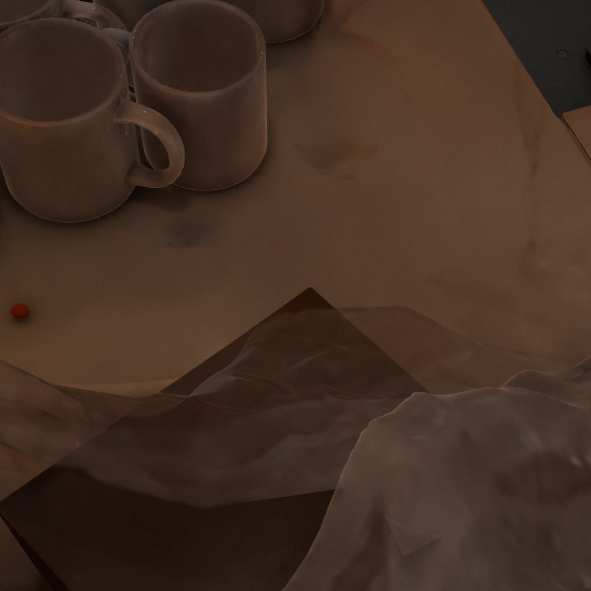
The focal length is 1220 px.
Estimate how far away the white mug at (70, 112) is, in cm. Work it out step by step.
Real size ≈ 12.1 cm
Endpoints: (28, 20), (115, 208)
Size in pixels = √((115 - 28)² + (208 - 20)²) = 207 px
Depth = focal length · real size / size in pixels = 1220 · 12.1 / 207 = 71.3 cm
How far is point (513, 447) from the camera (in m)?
0.516
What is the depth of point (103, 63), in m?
0.739
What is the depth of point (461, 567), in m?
0.480
